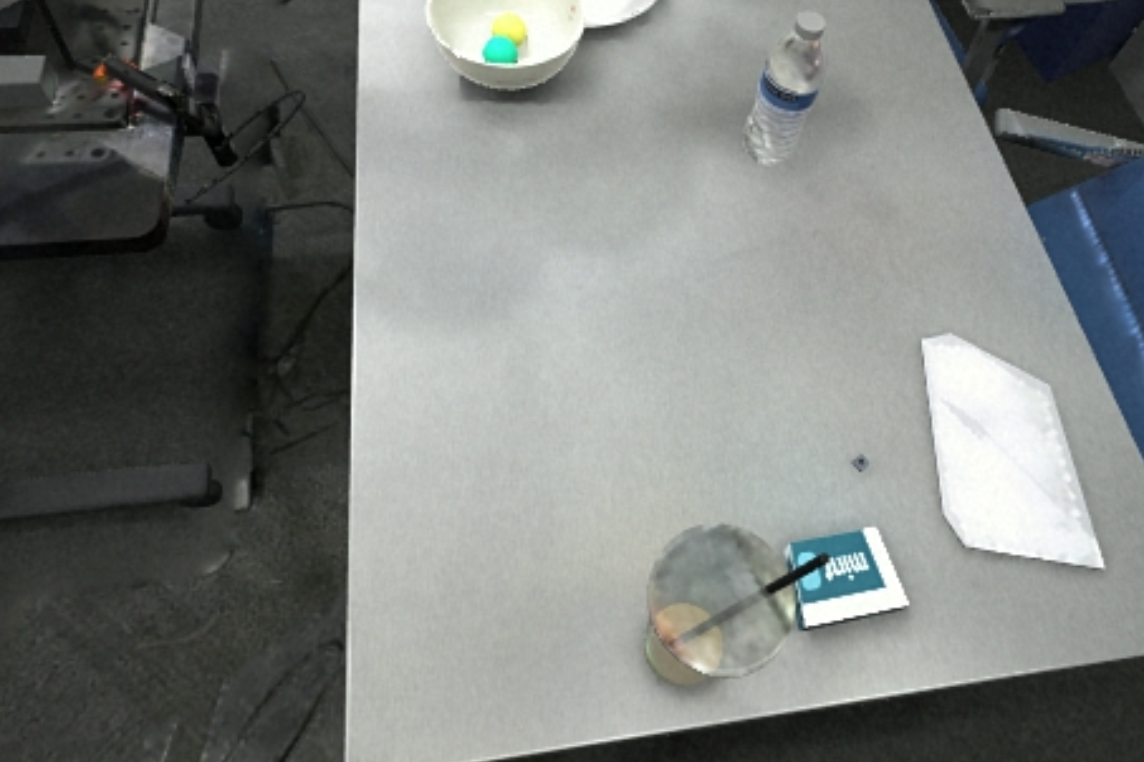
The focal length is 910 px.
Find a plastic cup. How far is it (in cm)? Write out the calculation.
Location: (710, 581)
Edges: (703, 683), (751, 532)
Span in pixels = sqrt((751 - 703)^2 + (683 - 532)^2) = 158 px
Real span ≈ 10.9 cm
Distance from the camera = focal length * real span / span in pixels = 910 * 10.9 / 158 = 62.8 cm
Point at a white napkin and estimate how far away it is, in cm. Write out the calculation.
Location: (981, 397)
Edges: (963, 341), (1028, 557)
Span in pixels = sqrt((1028 - 963)^2 + (557 - 341)^2) = 226 px
Real span ≈ 22.1 cm
Distance from the camera = focal length * real span / span in pixels = 910 * 22.1 / 226 = 89.0 cm
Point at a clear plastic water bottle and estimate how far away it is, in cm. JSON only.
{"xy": [796, 84], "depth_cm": 92.1}
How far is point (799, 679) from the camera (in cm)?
73.9
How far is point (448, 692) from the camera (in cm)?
69.9
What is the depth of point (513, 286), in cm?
90.6
